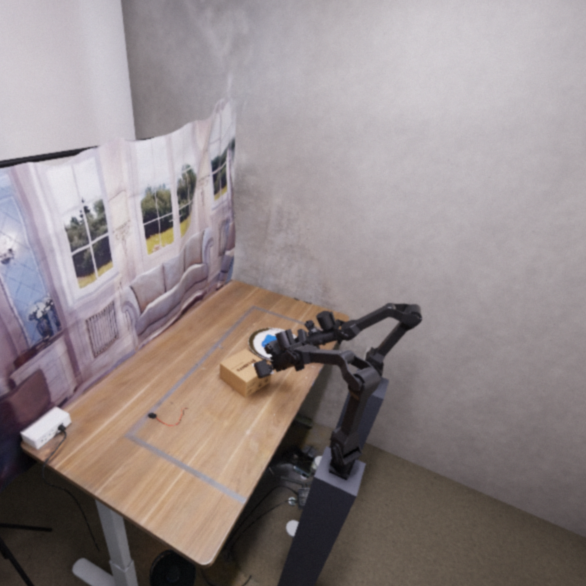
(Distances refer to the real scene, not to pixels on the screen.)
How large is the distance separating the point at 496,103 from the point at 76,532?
256.4 centimetres

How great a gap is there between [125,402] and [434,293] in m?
1.494

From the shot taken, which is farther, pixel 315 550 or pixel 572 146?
pixel 572 146

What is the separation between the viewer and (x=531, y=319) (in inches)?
72.69

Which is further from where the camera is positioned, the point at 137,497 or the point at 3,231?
the point at 137,497

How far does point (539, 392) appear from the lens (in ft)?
6.412

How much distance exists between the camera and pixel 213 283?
2.101 m

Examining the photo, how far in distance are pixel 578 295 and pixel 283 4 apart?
66.32 inches

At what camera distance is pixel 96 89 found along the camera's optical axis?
6.115ft

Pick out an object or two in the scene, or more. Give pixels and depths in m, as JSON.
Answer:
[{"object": "white power outlet box", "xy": [53, 420], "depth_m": 1.091}, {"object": "brown cardboard box", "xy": [232, 375], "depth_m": 1.424}, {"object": "floor fan", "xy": [166, 583], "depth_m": 1.418}]

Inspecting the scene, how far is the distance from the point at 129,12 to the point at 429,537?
3.061 metres

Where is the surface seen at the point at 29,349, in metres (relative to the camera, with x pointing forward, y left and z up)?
(0.991, 0.801, -0.175)

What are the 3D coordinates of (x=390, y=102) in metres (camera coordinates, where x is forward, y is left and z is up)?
(1.714, -0.350, 0.734)

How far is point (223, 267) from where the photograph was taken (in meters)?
2.103

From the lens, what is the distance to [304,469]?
1782mm

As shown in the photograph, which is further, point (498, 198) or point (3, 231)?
point (498, 198)

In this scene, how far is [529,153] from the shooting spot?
5.367 feet

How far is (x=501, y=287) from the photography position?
72.35 inches
